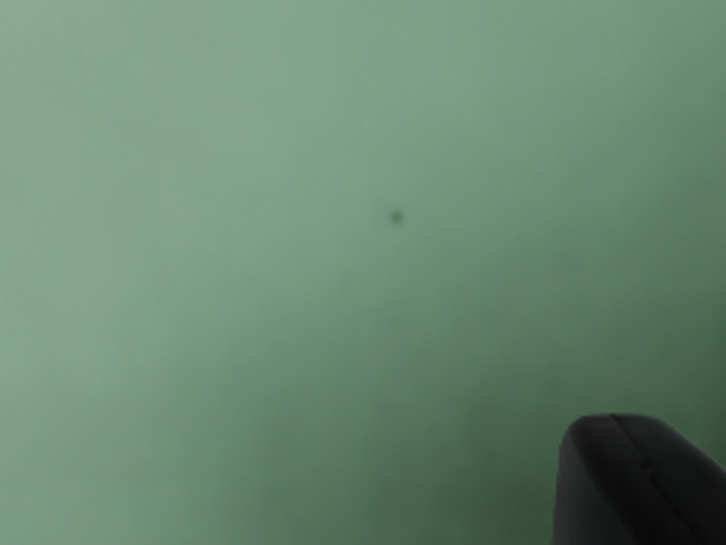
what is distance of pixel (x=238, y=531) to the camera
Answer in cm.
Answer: 32.5 cm
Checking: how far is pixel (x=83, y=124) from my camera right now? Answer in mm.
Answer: 316 mm
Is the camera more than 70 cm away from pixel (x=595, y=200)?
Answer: no
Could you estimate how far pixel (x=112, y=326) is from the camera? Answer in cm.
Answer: 31.9 cm
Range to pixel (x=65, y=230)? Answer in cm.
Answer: 31.6 cm
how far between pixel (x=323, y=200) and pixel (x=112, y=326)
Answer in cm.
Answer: 3.7 cm
